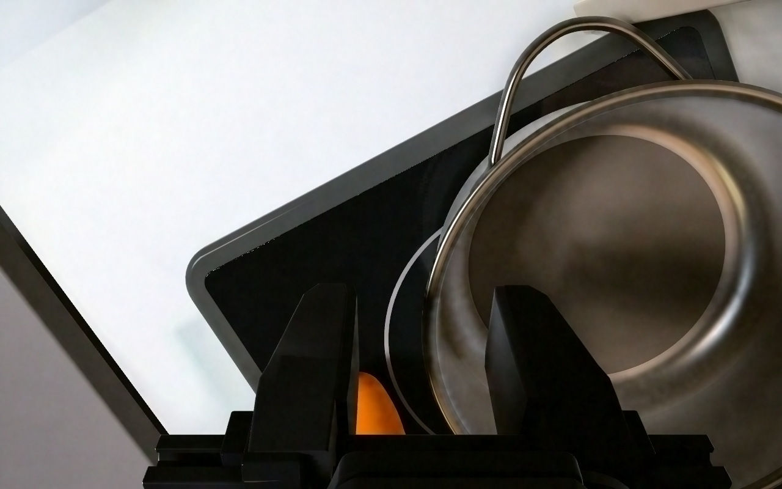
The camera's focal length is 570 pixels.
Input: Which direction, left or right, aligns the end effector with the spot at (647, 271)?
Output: right
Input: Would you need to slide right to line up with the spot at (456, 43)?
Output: yes
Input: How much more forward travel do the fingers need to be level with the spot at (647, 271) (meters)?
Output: 0.052 meters
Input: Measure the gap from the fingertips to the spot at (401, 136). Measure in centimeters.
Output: 7.3 centimeters
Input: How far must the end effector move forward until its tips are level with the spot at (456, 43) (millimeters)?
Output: 80 millimeters
